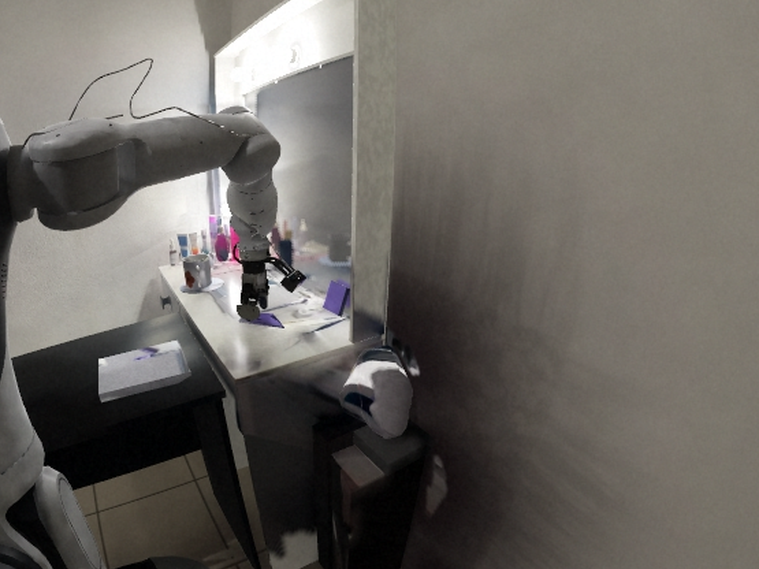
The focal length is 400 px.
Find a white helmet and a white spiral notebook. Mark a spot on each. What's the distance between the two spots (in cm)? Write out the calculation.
White helmet: at (386, 395), depth ≈ 82.3 cm
White spiral notebook: at (133, 364), depth ≈ 80.7 cm
Difference across the image ≈ 56.3 cm
Depth difference = 82.3 − 80.7 = 1.6 cm
Total distance = √(difference across the image² + depth difference²) = √(56.3² + 1.6²) = 56.3 cm
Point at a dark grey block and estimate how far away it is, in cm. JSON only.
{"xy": [389, 452], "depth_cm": 83.5}
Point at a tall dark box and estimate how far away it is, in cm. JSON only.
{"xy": [358, 513], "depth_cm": 84.8}
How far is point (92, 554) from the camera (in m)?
0.466
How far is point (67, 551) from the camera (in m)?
0.405
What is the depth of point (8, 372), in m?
0.380
